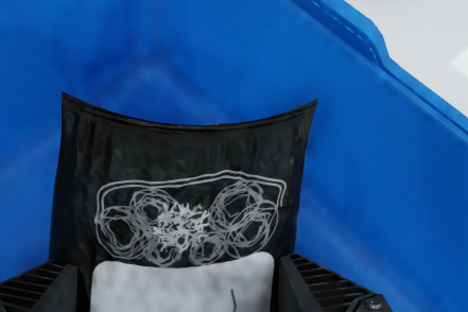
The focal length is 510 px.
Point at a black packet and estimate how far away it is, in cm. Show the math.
Location: (171, 215)
Edge pixels: (52, 201), (299, 208)
Apparent size = √((299 − 52)² + (208 − 201)²) = 247 px
True size ≈ 8.2 cm
Depth = focal length × true size ÷ apparent size = 510 × 8.2 ÷ 247 = 16.9 cm
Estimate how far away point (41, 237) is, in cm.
21.2
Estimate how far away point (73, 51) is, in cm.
22.2
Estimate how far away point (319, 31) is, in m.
0.183
